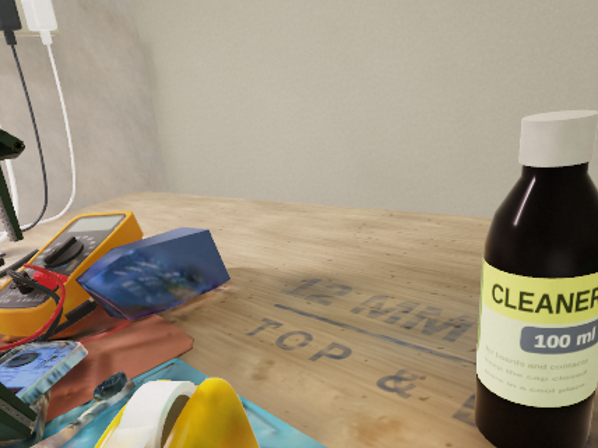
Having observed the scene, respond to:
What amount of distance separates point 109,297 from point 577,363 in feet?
1.178

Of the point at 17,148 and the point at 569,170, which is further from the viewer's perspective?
the point at 17,148

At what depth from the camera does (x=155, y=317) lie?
440mm

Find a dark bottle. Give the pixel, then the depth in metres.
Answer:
(548, 397), 0.206 metres

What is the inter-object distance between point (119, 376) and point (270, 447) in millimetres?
127

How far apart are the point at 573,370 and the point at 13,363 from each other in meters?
0.362

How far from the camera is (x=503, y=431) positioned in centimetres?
22.2

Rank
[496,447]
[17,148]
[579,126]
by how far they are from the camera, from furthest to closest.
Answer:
[17,148] → [496,447] → [579,126]

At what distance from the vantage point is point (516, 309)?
205 mm

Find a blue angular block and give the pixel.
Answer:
[179,258]

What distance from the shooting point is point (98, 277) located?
1.397 feet

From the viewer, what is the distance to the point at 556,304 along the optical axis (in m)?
0.195

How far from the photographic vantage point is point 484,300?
8.81 inches

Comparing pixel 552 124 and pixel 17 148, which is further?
pixel 17 148

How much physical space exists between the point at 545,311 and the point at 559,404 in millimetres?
44

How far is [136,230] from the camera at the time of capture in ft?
1.666

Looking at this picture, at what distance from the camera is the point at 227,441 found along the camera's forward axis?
225mm

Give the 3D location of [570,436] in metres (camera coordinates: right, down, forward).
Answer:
(0.122, 0.095, 0.212)

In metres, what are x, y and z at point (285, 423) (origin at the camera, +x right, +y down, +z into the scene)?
(-0.007, 0.112, 0.272)
